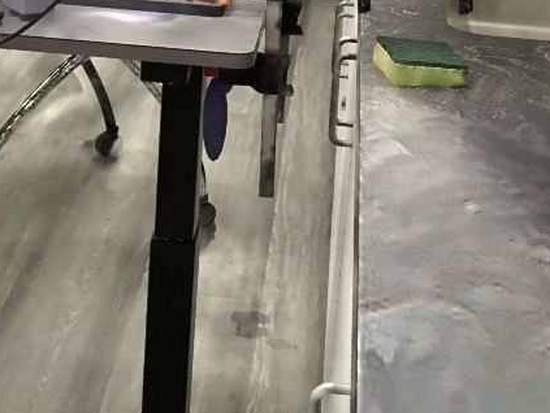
### The surface at (222,287) or the surface at (264,181), which one's closer?
The surface at (264,181)

### The surface at (144,37) is how far from the surface at (118,275), in metres? Roughly is fine.
1.6 meters

### how far away is the surface at (222,287) from the surface at (486,383)
[metres] Roughly is fine.
2.4 meters

